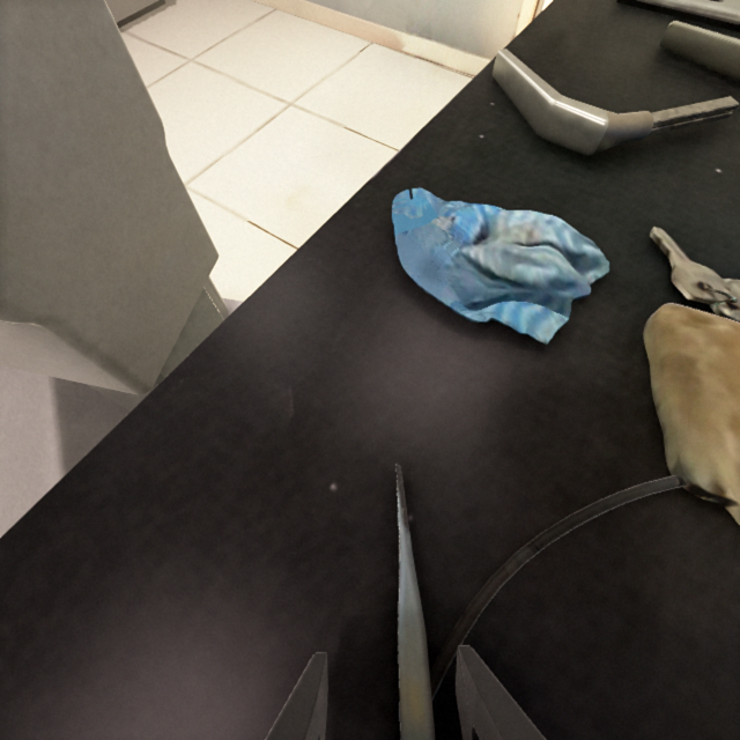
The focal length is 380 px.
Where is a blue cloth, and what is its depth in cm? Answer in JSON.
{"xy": [466, 254], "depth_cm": 16.2}
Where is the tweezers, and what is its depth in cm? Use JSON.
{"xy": [409, 645], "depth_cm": 10.5}
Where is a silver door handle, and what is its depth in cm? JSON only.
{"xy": [571, 116], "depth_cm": 19.1}
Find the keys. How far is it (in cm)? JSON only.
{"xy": [708, 289], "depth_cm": 15.7}
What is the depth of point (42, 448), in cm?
47.7
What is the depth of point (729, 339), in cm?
13.5
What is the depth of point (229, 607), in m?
0.114
